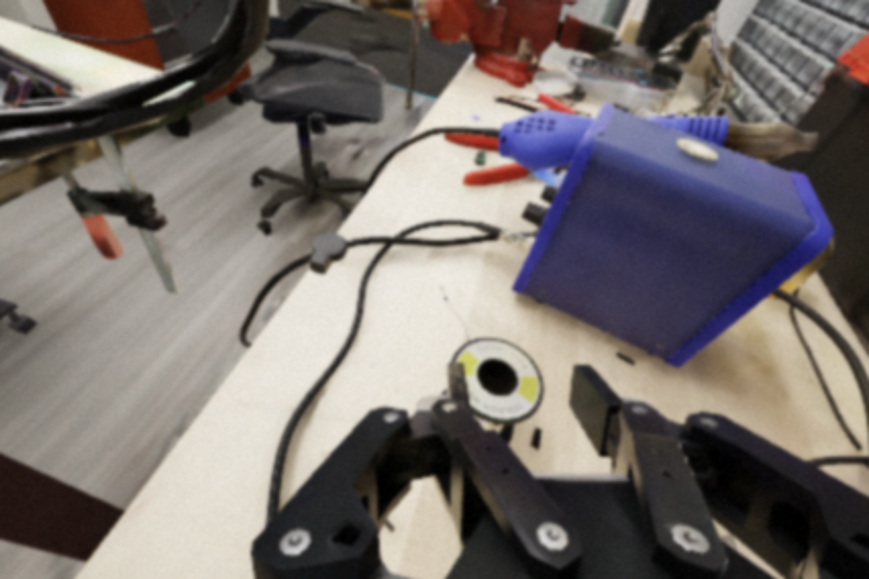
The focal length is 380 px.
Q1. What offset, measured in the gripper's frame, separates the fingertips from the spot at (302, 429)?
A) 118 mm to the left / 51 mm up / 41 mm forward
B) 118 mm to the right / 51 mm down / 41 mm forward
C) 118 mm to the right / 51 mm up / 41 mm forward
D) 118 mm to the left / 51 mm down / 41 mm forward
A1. D) 118 mm to the left / 51 mm down / 41 mm forward

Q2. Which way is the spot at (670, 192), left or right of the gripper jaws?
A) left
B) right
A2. B) right

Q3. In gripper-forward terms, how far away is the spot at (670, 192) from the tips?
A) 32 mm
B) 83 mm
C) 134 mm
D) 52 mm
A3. B) 83 mm

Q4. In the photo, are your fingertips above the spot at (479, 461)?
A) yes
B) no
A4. A) yes

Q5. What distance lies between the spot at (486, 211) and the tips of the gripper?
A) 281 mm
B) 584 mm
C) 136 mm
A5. A) 281 mm

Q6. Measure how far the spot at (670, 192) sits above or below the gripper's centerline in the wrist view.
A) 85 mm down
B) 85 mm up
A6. B) 85 mm up

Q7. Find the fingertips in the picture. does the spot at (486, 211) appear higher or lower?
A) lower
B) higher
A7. B) higher

